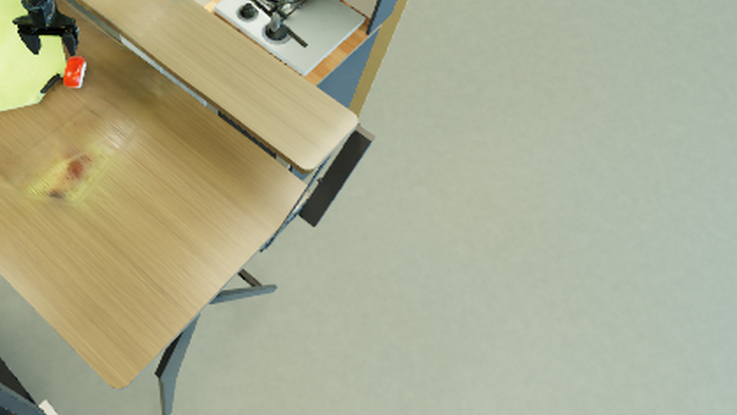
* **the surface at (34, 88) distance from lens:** 93.3 cm
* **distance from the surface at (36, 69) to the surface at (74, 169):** 22.0 cm
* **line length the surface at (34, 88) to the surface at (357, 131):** 55.1 cm
